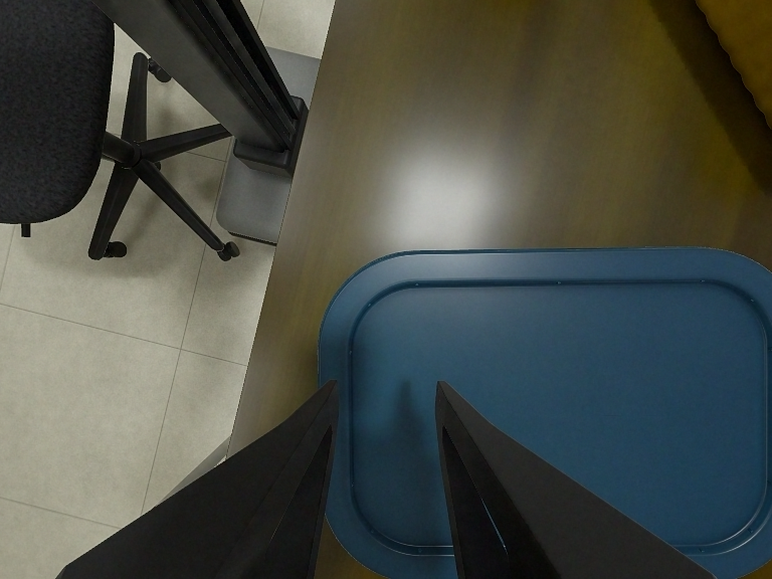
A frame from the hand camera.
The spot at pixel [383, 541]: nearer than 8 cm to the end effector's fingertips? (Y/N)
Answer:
N
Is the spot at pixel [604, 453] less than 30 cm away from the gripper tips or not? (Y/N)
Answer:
Y
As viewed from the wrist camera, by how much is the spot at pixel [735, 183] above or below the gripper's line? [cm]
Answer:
up 5.9
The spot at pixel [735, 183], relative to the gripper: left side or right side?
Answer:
right
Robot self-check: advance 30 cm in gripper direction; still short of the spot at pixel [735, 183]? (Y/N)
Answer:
N
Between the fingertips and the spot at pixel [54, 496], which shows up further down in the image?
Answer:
the spot at pixel [54, 496]
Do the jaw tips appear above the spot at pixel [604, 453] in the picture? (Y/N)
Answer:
Y
